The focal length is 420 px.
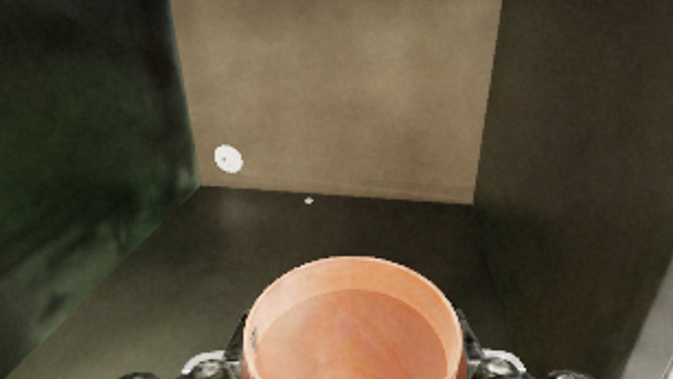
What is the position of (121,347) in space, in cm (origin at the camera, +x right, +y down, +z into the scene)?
(-12.9, 9.5, 26.3)

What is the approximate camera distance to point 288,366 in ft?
0.600

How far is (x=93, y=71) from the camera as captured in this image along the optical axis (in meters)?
0.287

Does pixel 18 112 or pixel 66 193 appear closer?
pixel 18 112

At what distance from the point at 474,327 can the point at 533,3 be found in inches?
7.83

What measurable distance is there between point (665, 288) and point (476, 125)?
26.8 cm

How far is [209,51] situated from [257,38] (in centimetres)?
4.8

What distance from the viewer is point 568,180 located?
17.6 cm

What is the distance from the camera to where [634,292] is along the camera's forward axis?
12.5 cm

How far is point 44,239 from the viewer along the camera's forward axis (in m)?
0.261

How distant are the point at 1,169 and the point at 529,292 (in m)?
0.287

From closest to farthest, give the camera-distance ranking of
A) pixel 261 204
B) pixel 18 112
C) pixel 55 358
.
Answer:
1. pixel 18 112
2. pixel 55 358
3. pixel 261 204

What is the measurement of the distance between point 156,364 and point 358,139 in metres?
0.241

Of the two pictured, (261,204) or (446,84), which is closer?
(446,84)

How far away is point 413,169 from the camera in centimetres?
39.7

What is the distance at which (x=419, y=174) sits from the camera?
0.398 metres

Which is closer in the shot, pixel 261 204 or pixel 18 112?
pixel 18 112

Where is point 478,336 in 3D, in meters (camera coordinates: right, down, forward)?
(0.089, 0.091, 0.261)

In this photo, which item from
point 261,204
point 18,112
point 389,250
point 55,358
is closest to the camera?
point 18,112

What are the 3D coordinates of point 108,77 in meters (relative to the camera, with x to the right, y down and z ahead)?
(-0.159, -0.079, 0.302)

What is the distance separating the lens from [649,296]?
11.7 centimetres

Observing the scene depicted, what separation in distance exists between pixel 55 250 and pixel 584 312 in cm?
29.1

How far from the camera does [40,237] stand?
0.258 meters
